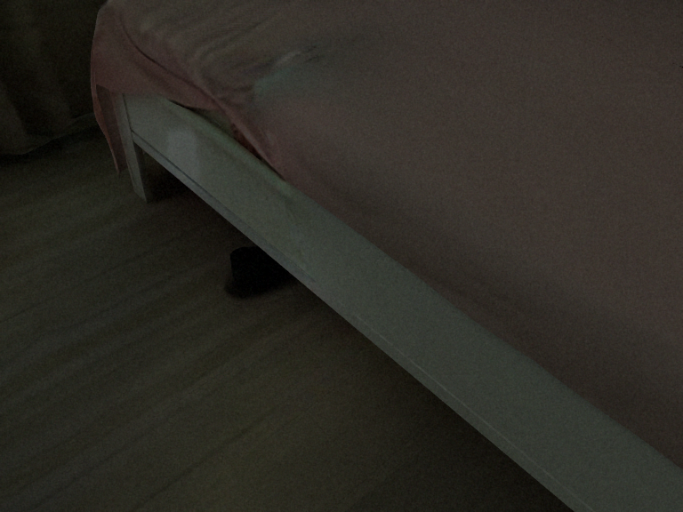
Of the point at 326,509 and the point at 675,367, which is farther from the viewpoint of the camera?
the point at 326,509

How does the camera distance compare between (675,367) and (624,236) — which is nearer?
(675,367)

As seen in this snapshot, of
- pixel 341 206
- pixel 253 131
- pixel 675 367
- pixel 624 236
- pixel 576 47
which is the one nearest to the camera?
pixel 675 367

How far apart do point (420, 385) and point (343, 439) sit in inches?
8.68

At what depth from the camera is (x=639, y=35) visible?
1.31 meters

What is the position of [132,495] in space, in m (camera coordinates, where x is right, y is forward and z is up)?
(-0.396, 1.111, -0.454)

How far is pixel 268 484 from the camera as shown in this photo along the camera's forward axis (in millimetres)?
1140

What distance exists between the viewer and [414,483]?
1.16 metres

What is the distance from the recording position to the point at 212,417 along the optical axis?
1.24 m

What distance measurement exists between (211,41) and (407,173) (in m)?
0.57

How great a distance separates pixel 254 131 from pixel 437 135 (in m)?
0.34

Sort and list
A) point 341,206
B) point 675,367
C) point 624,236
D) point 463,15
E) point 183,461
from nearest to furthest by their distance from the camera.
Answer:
point 675,367, point 624,236, point 341,206, point 183,461, point 463,15

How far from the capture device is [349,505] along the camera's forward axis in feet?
3.67

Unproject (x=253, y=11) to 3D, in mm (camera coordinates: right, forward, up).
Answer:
(-199, 1331, 556)

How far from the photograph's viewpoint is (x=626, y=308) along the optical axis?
0.72 metres

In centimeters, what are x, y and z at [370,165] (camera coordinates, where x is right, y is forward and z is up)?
(4.5, 92.2, 14.2)

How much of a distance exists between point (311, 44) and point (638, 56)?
2.241 feet

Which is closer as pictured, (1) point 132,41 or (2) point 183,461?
(2) point 183,461

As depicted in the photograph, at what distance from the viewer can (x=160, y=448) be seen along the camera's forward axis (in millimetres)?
1182

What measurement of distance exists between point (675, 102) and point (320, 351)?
88.6 centimetres

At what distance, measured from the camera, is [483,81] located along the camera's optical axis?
111.8cm

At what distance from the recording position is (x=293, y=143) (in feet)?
3.35

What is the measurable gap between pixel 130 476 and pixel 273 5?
106.2 cm
